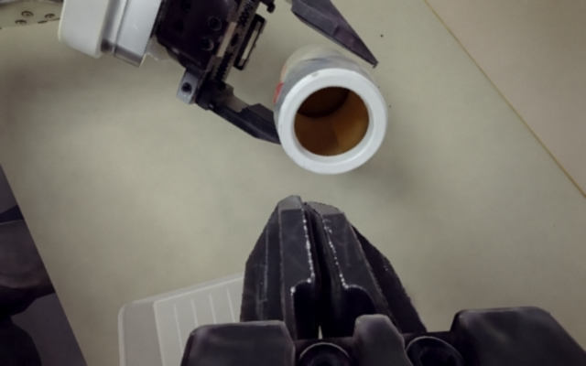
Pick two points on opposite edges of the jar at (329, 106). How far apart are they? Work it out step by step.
Actual span ≈ 4.3 cm
Edge pixels: (277, 131), (377, 85)
Span in the image = sqrt((377 - 277)^2 + (131 - 85)^2) = 110 px
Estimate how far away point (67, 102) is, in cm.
26.6
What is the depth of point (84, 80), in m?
0.271
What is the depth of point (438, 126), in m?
0.266
